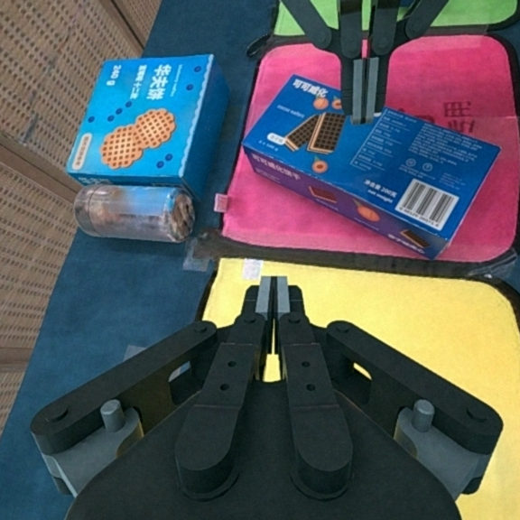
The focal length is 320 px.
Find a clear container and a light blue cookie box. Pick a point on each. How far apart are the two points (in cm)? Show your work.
Clear container: pixel (118, 213), depth ≈ 31.6 cm
Light blue cookie box: pixel (144, 142), depth ≈ 34.3 cm
Difference in the image plane ≈ 8.3 cm
Depth difference = 34.3 − 31.6 = 2.7 cm
Distance = √(difference in the image plane² + depth difference²) = √(8.3² + 2.7²) = 8.7 cm
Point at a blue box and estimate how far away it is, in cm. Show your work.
Location: (358, 164)
Opposite edges: (268, 105), (470, 205)
Apparent span = √((470 − 268)² + (205 − 105)²) = 225 px
Real span ≈ 21.3 cm
Distance from the camera = focal length × real span ÷ apparent span = 320 × 21.3 ÷ 225 = 30.3 cm
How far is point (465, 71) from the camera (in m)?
0.356
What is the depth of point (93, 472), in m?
0.077
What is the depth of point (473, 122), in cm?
33.5
